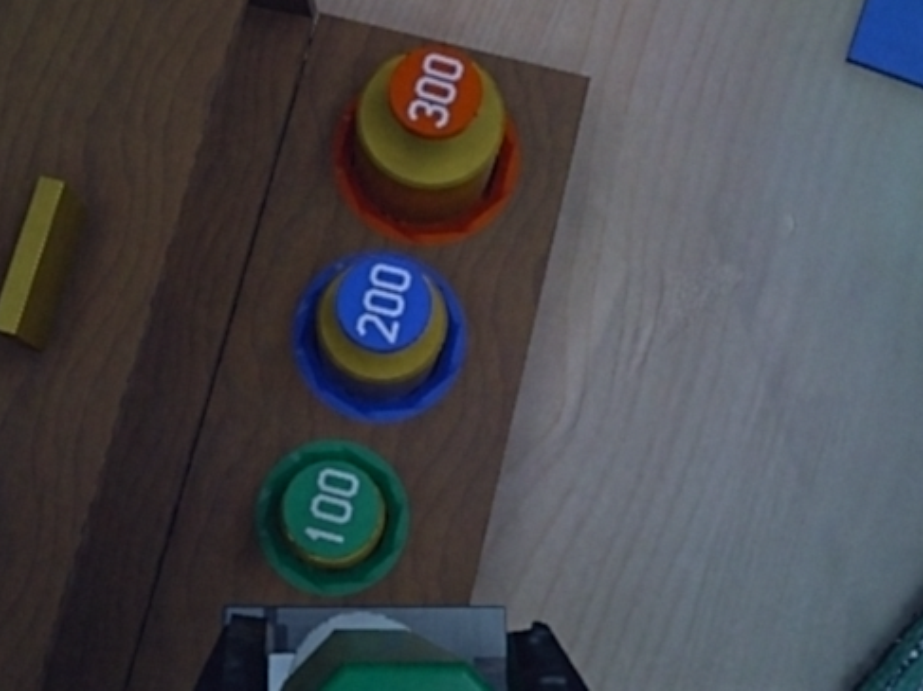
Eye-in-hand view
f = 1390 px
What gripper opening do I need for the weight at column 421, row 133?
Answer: 34 millimetres
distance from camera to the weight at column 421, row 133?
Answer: 308 millimetres
